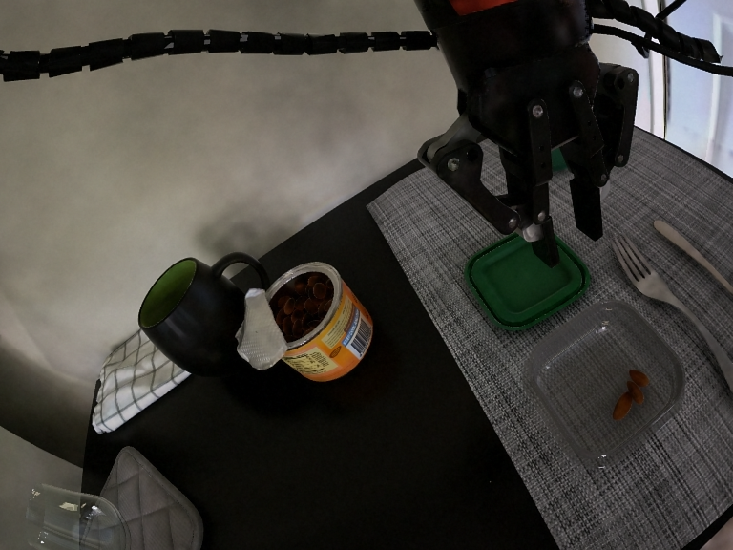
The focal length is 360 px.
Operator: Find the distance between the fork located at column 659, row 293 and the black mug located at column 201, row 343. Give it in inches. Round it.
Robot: 15 in.
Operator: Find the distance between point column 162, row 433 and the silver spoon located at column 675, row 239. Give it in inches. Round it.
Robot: 22 in.
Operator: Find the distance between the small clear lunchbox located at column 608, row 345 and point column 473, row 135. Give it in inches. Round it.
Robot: 7 in.
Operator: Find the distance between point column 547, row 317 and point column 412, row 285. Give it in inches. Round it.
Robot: 5 in.
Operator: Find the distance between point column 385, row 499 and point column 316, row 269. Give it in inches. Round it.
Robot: 7 in.
